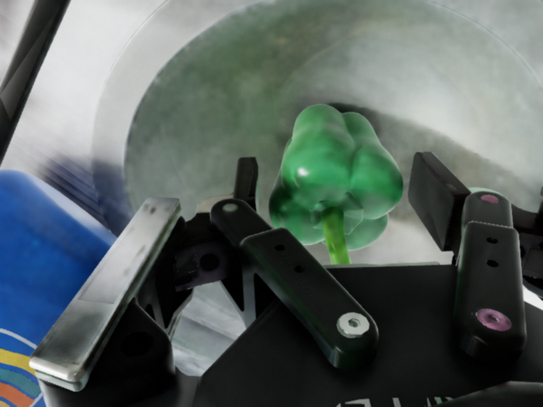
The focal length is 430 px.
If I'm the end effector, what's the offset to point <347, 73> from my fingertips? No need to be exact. right by 1 cm, up by 3 cm and forward by 2 cm
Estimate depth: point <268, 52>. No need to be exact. 16 cm
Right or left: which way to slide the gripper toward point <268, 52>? left
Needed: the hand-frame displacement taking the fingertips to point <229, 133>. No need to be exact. left by 4 cm, up by 1 cm and forward by 2 cm
